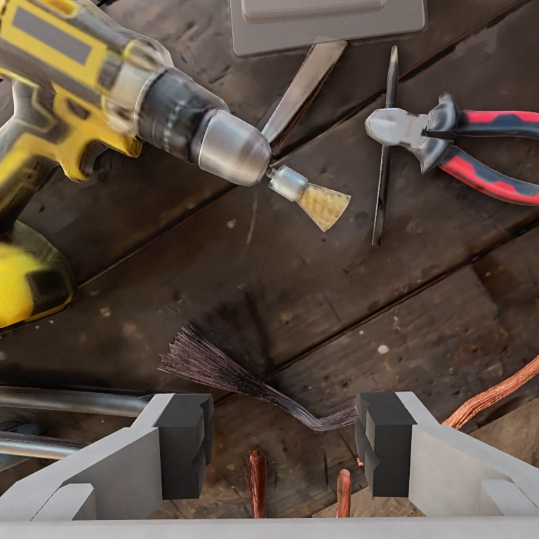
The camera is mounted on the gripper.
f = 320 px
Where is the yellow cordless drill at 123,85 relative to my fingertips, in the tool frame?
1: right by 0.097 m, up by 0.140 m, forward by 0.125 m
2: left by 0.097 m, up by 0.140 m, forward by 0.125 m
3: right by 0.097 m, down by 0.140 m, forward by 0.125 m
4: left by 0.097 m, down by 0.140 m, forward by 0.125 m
2
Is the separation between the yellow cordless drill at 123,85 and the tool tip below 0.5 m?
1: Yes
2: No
1
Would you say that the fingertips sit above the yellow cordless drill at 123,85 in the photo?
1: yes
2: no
2
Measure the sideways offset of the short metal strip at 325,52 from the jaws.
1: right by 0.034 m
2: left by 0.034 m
1
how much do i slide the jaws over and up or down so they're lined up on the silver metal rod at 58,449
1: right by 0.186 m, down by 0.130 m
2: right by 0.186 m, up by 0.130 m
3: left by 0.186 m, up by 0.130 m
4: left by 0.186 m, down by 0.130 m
4
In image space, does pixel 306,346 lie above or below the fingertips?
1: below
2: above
2
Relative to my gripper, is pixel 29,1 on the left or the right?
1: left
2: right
1
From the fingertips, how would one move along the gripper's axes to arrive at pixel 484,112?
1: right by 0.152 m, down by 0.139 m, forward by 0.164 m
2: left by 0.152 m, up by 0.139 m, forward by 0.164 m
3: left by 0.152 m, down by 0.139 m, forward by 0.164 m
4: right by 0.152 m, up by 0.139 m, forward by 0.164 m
4
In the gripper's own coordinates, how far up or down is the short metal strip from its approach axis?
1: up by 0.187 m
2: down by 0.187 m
1
